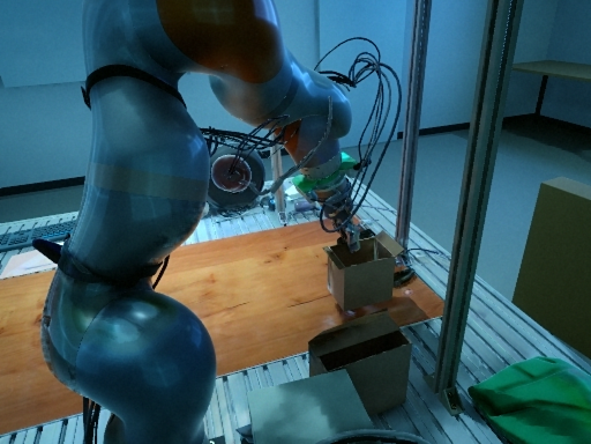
the open carton at (357, 341) observed depth (centimeters): 74
camera distance difference pixel (540, 243) vs pixel (84, 375) (centimeters): 147
closer to viewer pixel (272, 389) vs pixel (95, 360): pixel (95, 360)
the open carton at (357, 341)–pixel (84, 375) distance (centimeters): 45
depth at pixel (142, 405) (centimeters): 43
distance camera to pixel (143, 412) (centimeters): 44
pixel (109, 149) distance from viewpoint (centimeters): 42
